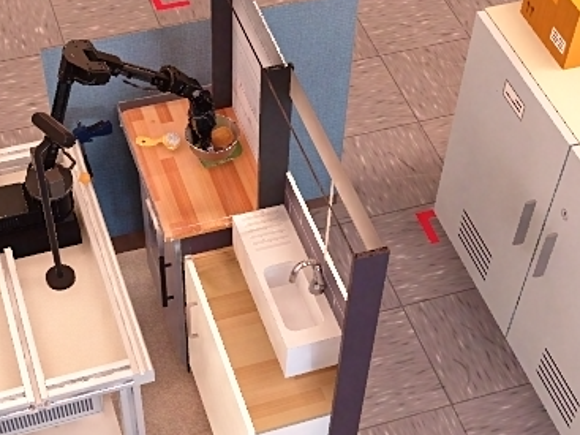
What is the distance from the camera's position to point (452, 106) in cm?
329.4

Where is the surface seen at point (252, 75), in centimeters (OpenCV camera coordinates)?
(-7.8, -28.9, 226.0)

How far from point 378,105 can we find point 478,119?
73.7 cm

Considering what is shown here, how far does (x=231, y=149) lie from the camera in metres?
2.360

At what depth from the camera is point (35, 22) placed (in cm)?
347.4

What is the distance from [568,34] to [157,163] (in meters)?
0.895

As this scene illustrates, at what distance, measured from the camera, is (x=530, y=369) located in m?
2.593

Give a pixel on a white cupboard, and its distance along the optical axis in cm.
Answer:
[226, 421], 225.7 cm

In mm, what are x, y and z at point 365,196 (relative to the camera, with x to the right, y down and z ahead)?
(207, -55, 3039)

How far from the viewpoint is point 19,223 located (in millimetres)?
2213

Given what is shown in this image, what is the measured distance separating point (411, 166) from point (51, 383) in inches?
56.52

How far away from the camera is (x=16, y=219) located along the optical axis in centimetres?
220.0

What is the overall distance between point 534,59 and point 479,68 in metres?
0.175

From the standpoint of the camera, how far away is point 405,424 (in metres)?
2.563

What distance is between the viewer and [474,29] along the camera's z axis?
8.187ft
